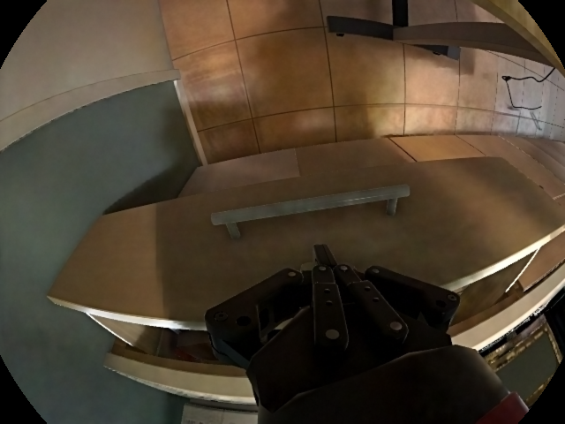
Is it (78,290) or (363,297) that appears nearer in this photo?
(363,297)

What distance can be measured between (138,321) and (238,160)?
0.76 metres

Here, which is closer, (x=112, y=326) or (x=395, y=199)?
(x=395, y=199)

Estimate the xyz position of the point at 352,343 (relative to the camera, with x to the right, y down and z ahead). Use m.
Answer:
(0.026, 0.048, 0.068)

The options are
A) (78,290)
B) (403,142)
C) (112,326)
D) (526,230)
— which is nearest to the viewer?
(526,230)

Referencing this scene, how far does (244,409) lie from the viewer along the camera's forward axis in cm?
30.5

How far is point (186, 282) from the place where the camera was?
0.18 meters

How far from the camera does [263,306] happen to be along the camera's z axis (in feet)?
0.31

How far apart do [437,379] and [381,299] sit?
0.196 ft

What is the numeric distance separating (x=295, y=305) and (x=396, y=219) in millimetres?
144

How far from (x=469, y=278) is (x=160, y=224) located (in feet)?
1.16

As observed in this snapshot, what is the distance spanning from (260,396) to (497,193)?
0.34 metres

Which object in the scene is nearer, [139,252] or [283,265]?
[283,265]

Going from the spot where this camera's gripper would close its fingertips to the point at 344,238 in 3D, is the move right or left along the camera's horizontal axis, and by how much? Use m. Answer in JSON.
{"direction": "right", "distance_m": 0.028}

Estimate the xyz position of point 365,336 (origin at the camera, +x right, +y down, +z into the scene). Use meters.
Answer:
(0.032, 0.048, 0.070)

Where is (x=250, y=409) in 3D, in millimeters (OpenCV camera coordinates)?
(-64, 393, 305)

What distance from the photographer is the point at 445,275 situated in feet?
0.45

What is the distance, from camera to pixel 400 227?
0.622ft

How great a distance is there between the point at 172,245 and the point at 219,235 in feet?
0.20

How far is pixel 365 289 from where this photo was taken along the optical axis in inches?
3.59

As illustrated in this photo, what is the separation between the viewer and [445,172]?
9.78 inches

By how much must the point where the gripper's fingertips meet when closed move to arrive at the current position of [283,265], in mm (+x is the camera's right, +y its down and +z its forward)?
(-28, 11, 14)

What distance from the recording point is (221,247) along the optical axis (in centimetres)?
21.1

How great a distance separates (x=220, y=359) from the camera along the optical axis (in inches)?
3.16

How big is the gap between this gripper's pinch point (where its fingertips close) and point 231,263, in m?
0.08

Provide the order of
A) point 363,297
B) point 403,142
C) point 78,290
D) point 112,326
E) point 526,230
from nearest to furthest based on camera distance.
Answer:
point 363,297 → point 526,230 → point 78,290 → point 112,326 → point 403,142

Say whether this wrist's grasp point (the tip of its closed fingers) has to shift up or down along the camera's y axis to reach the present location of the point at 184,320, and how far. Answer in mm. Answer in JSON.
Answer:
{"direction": "down", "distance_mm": 53}
